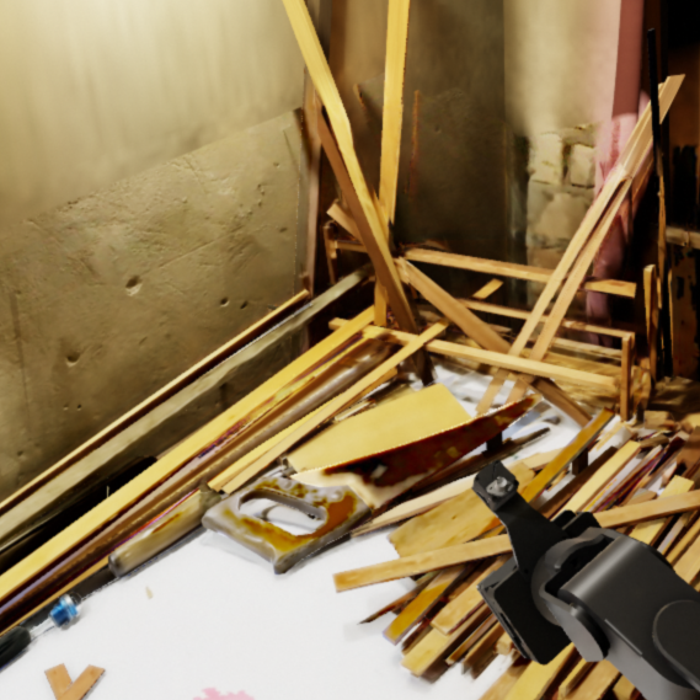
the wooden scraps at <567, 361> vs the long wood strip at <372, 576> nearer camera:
long wood strip
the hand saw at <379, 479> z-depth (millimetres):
1145
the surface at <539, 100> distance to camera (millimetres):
1729
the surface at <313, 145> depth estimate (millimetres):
1336
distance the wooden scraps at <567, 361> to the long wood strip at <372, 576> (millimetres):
531
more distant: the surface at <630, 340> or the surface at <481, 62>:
surface at <481, 62>
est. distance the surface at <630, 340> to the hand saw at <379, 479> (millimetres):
343
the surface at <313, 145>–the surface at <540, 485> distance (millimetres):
572
